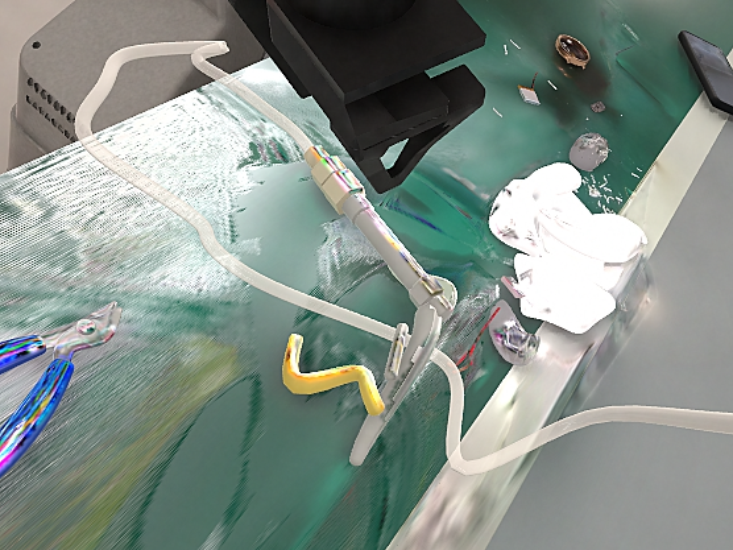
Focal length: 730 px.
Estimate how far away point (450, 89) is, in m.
0.311
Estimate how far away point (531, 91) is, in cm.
74.1
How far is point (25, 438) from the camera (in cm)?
32.5
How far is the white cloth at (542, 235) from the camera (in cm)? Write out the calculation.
True size ≈ 13.2 cm
Edge pixels: (498, 194), (615, 302)
Size in the image = √((615 − 498)² + (302 − 194)²) = 159 px
Depth = focal length × true size ÷ size in the image = 730 × 13.2 ÷ 159 = 60.6 cm
